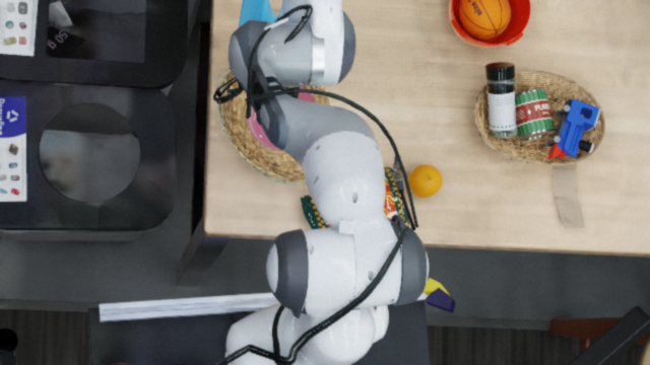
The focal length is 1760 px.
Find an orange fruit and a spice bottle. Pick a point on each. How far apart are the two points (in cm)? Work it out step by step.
Orange fruit: pixel (425, 179), depth ≈ 292.7 cm
Spice bottle: pixel (499, 121), depth ≈ 294.5 cm
Offset in the image plane ≈ 16.0 cm
Depth offset = 294.5 - 292.7 = 1.8 cm
Distance = √(offset in the image plane² + depth offset²) = √(16.0² + 1.8²) = 16.1 cm
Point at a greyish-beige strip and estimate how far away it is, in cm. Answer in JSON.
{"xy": [564, 204], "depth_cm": 300.9}
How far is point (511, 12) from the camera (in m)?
3.04
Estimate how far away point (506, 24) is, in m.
2.99
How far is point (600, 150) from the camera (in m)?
3.04
